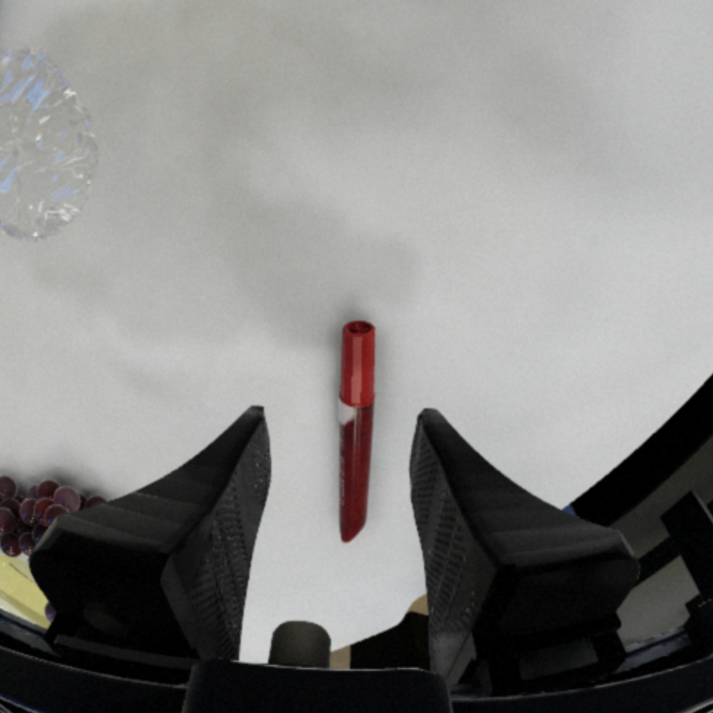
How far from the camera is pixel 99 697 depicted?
32 mm

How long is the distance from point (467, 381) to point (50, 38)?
220mm

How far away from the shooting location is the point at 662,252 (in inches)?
5.94

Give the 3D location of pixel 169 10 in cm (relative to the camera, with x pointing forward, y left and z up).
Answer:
(10.4, 6.3, 11.3)

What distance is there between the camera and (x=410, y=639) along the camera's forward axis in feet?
1.275

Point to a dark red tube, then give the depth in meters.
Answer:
(350, 484), 0.196 meters

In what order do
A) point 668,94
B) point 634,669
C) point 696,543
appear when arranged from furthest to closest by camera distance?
point 696,543 > point 668,94 > point 634,669

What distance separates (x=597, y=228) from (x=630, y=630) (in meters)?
0.719

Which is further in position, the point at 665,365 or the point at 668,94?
the point at 665,365

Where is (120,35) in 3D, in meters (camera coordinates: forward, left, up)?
(0.107, 0.084, 0.108)

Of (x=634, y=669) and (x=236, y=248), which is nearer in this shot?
(x=634, y=669)

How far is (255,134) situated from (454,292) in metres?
0.091

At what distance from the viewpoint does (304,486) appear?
0.218 m

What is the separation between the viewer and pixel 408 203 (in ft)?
0.468

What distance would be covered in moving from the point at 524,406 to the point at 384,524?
0.338 ft

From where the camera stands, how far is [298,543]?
0.247 m

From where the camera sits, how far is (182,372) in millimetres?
181

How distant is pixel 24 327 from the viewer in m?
0.171
